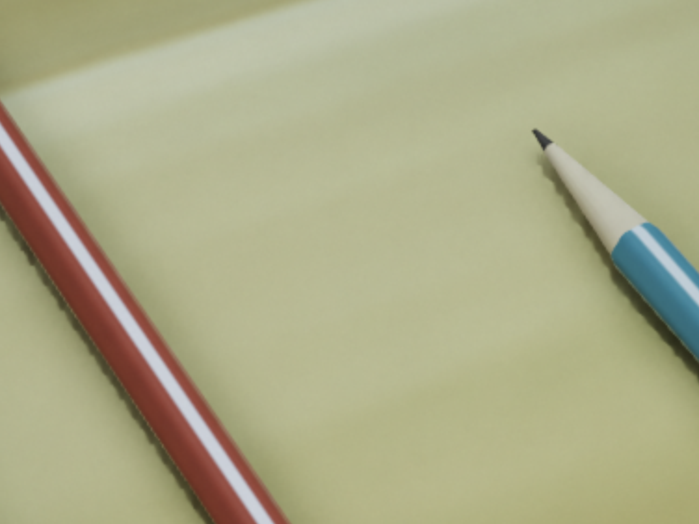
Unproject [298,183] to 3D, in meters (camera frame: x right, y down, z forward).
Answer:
(-0.006, -0.010, 0.479)

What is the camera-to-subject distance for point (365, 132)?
1.589ft

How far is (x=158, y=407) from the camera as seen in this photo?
0.45 m

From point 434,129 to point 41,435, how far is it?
69mm

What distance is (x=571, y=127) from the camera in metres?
0.49

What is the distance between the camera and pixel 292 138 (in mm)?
483

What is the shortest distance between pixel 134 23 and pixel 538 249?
64 mm

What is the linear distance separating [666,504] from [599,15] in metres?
0.08

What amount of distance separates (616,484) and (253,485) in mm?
44

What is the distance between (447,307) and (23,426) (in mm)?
54

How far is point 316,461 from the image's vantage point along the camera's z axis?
0.45 meters

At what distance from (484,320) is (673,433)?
0.092 feet

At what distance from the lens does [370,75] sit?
0.49 metres

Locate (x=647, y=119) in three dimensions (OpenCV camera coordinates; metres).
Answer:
(0.038, -0.018, 0.487)

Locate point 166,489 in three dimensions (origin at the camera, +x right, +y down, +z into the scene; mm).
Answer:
(-21, 27, 447)

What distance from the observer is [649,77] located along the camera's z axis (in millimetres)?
492

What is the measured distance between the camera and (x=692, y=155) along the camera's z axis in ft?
1.58

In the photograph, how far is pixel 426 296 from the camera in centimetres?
46.7
